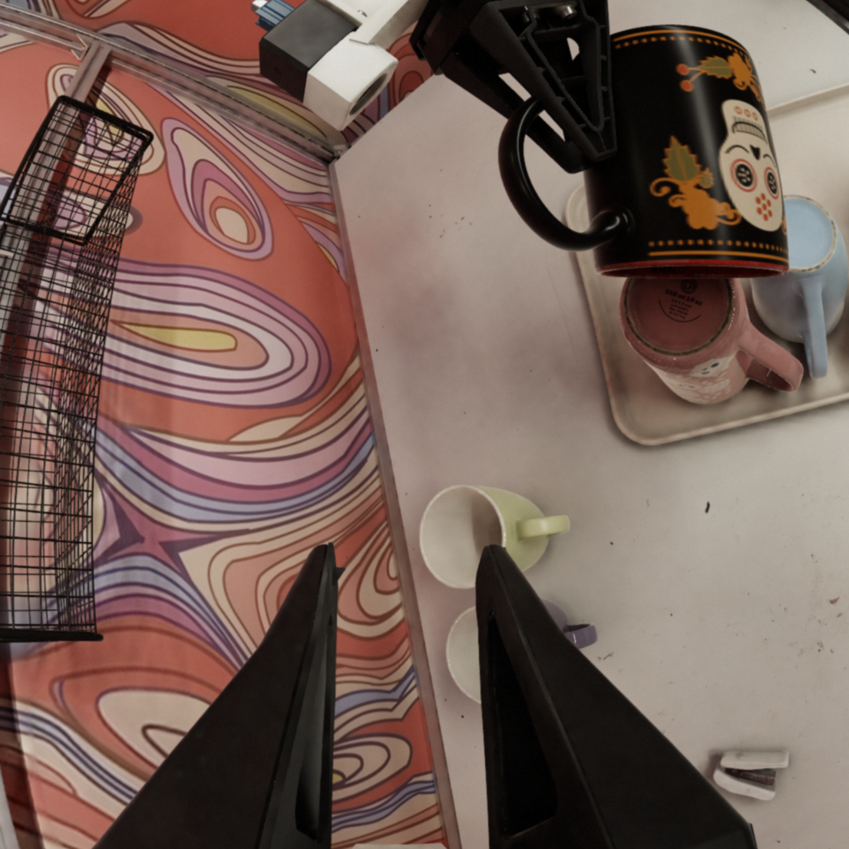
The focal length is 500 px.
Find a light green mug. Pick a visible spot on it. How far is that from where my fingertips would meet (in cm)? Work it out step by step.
Where the fingertips would meet: pixel (410, 566), depth: about 11.0 cm
Light green mug: pixel (507, 525), depth: about 36.2 cm
Forward = object depth - fingertip depth = 36.2 - 11.0 = 25.2 cm
Right of the fingertips: about 8.7 cm
Down from the fingertips: about 3.2 cm
Straight-line distance = sqrt(forward^2 + right^2 + down^2) = sqrt(25.2^2 + 8.7^2 + 3.2^2) = 26.9 cm
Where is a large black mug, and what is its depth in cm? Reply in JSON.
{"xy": [706, 100], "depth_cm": 14.3}
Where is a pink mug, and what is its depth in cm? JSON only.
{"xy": [676, 318], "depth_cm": 27.0}
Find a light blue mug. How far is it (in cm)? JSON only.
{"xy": [798, 314], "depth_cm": 25.1}
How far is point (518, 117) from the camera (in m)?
0.168
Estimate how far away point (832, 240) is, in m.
0.201
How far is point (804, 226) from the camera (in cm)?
21.6
